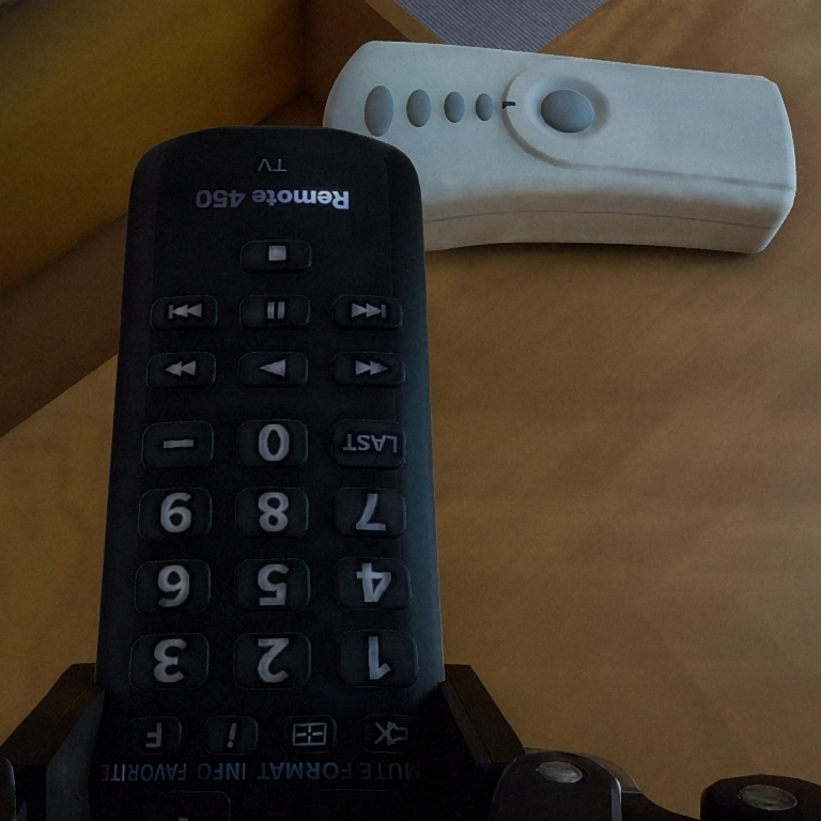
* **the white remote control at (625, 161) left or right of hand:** right
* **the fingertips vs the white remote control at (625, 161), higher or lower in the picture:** lower
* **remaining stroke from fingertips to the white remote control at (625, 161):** 0.101 metres
